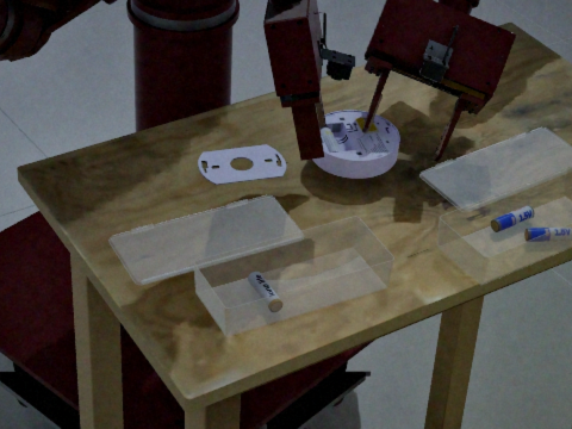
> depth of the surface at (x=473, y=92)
1.48m.
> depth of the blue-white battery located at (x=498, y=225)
1.43m.
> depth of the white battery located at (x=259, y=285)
1.33m.
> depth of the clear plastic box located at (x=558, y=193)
1.49m.
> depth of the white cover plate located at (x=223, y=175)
1.49m.
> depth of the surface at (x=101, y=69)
2.97m.
